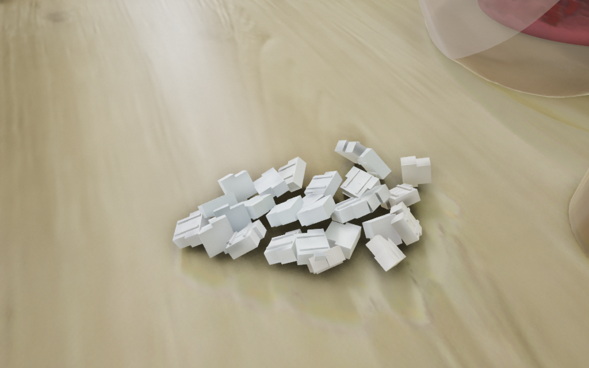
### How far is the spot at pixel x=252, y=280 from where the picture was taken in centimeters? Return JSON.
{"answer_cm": 9.8}

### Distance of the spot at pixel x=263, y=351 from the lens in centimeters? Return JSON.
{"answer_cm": 8.6}

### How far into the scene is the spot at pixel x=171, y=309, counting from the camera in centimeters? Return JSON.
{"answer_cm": 9.3}

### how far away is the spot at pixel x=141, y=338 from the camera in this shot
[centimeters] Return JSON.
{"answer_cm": 8.8}

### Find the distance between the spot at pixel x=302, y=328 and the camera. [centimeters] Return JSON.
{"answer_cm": 9.0}

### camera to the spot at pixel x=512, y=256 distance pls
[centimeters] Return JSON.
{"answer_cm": 10.4}

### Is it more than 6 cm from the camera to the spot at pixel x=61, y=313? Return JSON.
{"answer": true}

